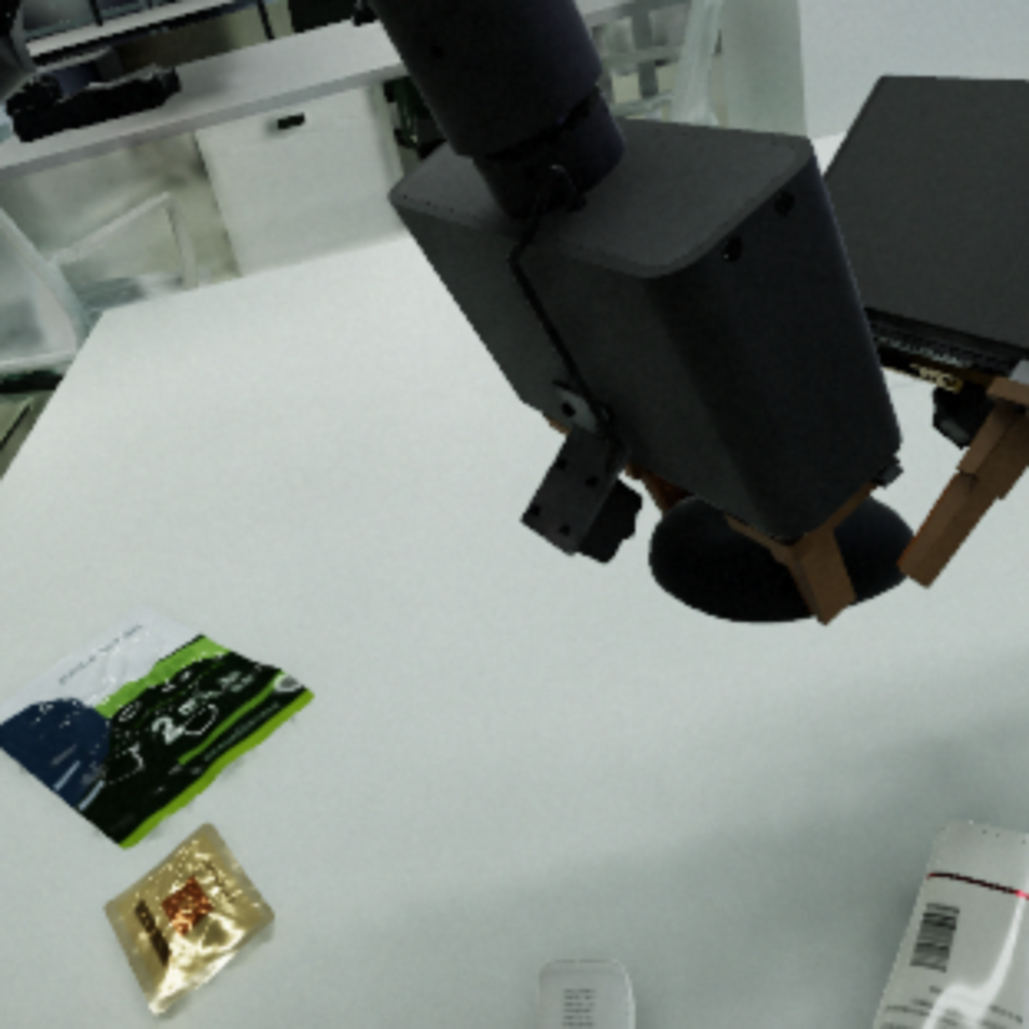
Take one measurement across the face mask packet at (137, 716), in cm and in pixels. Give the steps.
Real span: about 11.7 cm
Opposite edges: (49, 789), (224, 645)
Span in the image = sqrt((224 - 49)^2 + (789 - 645)^2) = 227 px
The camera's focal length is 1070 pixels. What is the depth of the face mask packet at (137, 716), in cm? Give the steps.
Depth = focal length * real span / span in the image = 1070 * 11.7 / 227 = 55.1 cm
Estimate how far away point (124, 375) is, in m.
1.033
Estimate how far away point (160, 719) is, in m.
0.546
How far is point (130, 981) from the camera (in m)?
0.422
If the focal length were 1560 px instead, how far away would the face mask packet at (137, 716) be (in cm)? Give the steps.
Depth = focal length * real span / span in the image = 1560 * 11.7 / 227 = 80.4 cm
